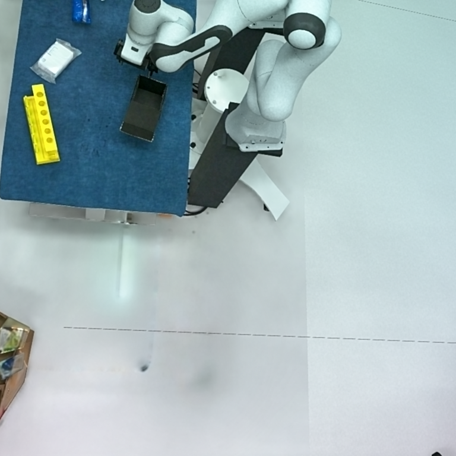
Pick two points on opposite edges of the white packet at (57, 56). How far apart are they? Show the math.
True size ≈ 15.7 cm
Edge pixels: (41, 77), (69, 43)
Apparent size = √((69 - 41)² + (77 - 43)²) = 44 px
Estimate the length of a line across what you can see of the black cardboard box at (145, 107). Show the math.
True size ≈ 10.8 cm
Edge pixels: (129, 102), (161, 113)
Apparent size = √((161 - 129)² + (113 - 102)²) = 34 px
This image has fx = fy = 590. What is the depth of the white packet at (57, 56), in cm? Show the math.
Distance = focal length · true size / apparent size = 590 · 15.7 / 44 = 210.5 cm
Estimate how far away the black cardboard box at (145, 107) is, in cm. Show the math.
Distance = focal length · true size / apparent size = 590 · 10.8 / 34 = 187.4 cm
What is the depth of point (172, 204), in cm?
196.4
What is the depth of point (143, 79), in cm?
198.8
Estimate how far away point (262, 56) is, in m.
1.745
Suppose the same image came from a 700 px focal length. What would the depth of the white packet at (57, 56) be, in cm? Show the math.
Distance = focal length · true size / apparent size = 700 · 15.7 / 44 = 249.8 cm
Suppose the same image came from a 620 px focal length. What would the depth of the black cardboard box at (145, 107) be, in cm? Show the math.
Distance = focal length · true size / apparent size = 620 · 10.8 / 34 = 196.9 cm
